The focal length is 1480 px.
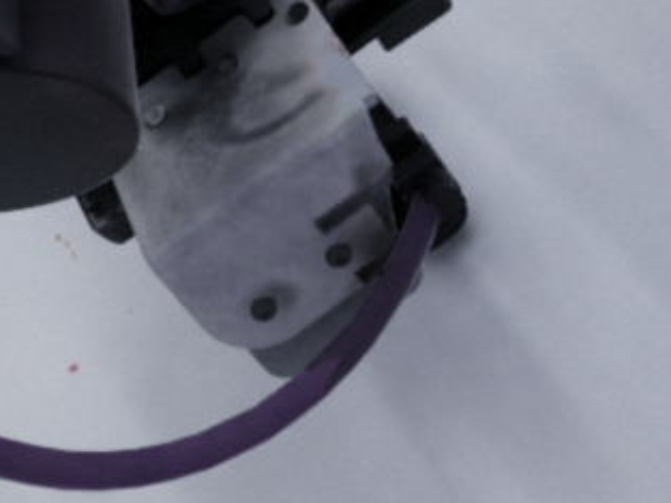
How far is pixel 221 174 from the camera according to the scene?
12.33 inches

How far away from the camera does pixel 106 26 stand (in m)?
0.243

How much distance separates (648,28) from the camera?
1.563 ft

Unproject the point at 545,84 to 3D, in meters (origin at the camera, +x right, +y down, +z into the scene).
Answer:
(0.069, -0.055, 0.478)

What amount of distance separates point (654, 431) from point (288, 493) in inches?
4.25

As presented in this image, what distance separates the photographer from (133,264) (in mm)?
494

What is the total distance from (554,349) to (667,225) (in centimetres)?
5.2

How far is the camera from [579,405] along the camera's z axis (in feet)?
1.400

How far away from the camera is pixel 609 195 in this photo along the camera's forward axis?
1.488 ft

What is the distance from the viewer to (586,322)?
0.437 metres

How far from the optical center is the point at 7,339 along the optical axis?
495 millimetres

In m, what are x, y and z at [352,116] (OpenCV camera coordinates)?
(0.004, -0.028, 0.303)

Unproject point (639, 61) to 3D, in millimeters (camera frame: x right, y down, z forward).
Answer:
(99, -62, 472)

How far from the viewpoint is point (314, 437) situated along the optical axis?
1.467 feet
